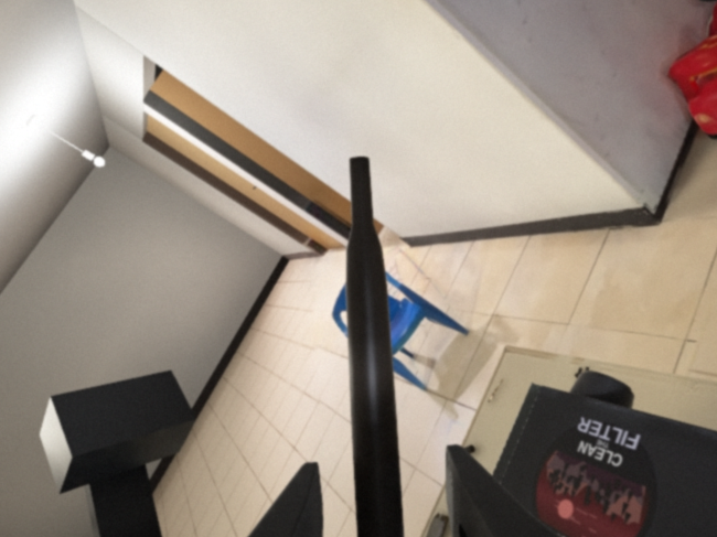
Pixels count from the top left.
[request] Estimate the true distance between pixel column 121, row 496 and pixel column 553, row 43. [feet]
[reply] about 5.9 ft
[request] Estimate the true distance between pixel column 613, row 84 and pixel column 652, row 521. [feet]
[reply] about 6.1 ft
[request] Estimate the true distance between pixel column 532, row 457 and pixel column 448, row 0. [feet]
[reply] about 4.8 ft
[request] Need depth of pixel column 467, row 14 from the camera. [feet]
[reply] about 4.9 ft
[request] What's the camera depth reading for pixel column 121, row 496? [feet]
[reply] about 0.6 ft
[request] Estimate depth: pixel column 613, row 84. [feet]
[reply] about 5.7 ft
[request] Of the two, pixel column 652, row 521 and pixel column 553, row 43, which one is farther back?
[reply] pixel column 553, row 43
